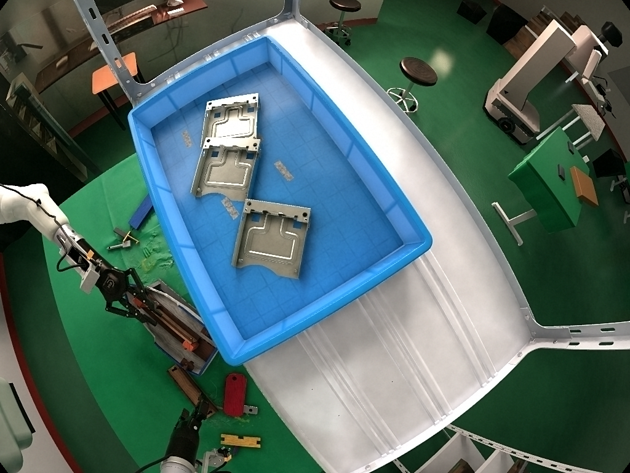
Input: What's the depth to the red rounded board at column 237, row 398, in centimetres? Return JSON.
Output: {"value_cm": 60.8}
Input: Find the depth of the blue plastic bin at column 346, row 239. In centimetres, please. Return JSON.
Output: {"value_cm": 44.7}
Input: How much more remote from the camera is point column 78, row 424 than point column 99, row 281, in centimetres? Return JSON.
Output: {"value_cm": 52.3}
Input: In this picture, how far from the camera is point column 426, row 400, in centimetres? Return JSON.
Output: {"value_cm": 39.5}
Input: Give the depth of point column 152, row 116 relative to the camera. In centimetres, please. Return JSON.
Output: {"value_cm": 48.1}
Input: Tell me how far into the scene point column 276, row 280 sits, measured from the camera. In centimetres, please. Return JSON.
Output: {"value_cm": 43.7}
